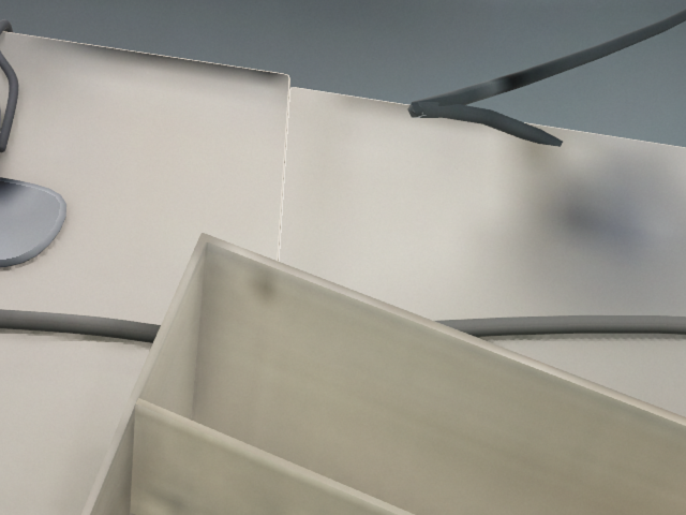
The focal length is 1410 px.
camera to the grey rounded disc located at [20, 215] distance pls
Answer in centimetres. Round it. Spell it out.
sixty-three centimetres
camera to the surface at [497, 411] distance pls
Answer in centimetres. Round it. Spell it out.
forty-nine centimetres
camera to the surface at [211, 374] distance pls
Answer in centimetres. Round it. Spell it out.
fifty-four centimetres
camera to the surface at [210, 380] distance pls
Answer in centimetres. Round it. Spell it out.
fifty-four centimetres
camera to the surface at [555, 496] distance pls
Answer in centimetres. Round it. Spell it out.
fifty-one centimetres
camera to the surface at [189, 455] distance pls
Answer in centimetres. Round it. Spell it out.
forty-eight centimetres
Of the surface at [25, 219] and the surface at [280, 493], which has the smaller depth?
the surface at [280, 493]
